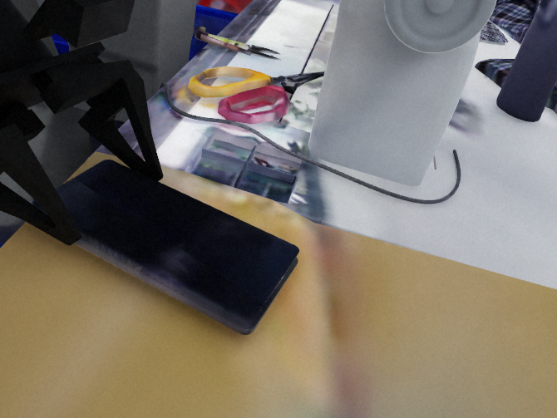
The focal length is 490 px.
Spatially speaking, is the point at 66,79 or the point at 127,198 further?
the point at 127,198

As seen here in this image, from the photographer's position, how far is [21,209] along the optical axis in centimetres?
30.4

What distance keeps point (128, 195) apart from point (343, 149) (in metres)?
0.219

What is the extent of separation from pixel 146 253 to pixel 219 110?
0.792ft

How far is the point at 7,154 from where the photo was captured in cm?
26.8

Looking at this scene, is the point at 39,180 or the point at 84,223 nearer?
the point at 39,180

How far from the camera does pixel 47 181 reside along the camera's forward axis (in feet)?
0.947

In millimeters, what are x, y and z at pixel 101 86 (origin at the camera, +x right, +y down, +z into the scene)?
(-121, -83, 335)

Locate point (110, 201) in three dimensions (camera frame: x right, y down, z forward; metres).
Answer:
(-0.118, -0.005, 0.345)

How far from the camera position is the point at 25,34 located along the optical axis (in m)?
0.289

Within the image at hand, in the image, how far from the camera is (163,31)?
776mm

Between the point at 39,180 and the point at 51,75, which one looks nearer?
the point at 39,180

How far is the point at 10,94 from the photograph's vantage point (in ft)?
1.002

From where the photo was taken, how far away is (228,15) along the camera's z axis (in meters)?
1.888

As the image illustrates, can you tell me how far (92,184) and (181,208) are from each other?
66mm

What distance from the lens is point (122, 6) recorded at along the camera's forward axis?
0.908 ft

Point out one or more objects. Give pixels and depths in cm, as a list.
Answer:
- tall navy thread cone [544,46]: 65.0 cm
- black smartphone [224,247]: 33.5 cm
- scissors [269,87]: 57.0 cm

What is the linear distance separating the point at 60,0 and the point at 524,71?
0.627 m
